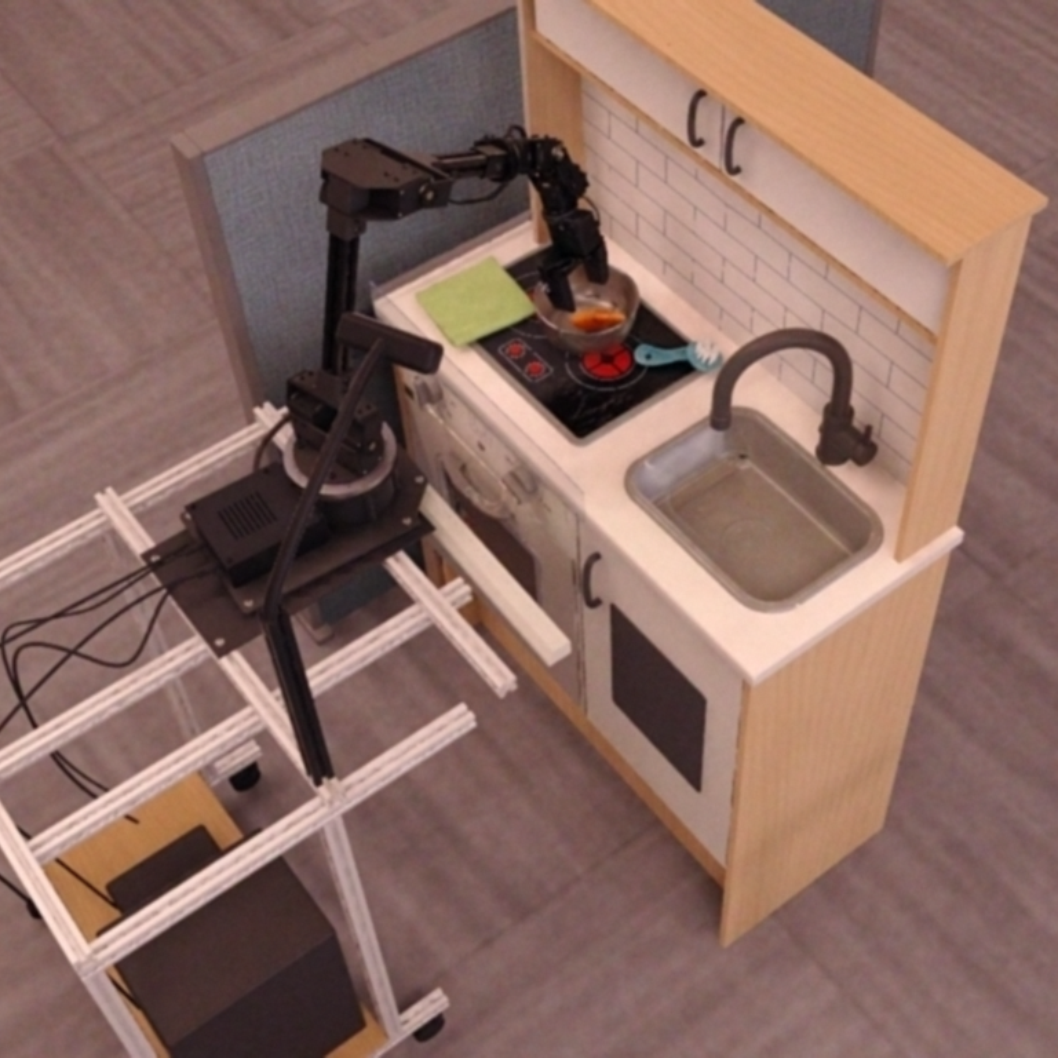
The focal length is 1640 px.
The green cloth at [453, 298] is approximately 11 centimeters in width.
